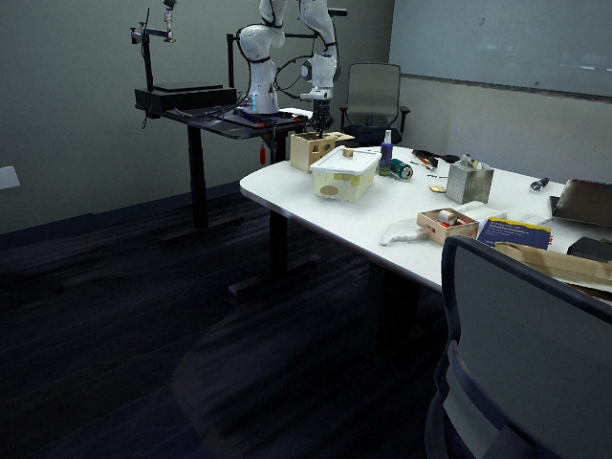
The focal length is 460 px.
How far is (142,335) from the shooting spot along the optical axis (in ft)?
7.03

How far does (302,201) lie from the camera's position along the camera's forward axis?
5.531 ft

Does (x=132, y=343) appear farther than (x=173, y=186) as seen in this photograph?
No

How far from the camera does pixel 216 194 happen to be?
12.527 ft

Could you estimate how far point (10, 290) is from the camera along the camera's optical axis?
244.9 centimetres

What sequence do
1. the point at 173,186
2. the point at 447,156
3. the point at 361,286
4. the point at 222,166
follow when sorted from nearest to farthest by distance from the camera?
the point at 447,156 → the point at 361,286 → the point at 173,186 → the point at 222,166

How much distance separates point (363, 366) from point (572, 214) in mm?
1009

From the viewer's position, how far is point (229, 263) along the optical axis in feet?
9.19

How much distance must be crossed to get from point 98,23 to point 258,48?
53.16 inches

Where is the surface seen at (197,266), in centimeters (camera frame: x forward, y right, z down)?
(275.4, -64.5, 21.9)

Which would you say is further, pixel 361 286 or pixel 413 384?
pixel 361 286

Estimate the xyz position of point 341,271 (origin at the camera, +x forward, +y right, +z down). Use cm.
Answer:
(276.1, 21.3, 24.8)

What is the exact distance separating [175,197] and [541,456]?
10.458ft

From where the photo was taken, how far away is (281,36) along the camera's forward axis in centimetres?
216.5

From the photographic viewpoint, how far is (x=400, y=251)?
1.33 m

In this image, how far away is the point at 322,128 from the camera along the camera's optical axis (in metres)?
2.02

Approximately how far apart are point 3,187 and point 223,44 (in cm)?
176.7
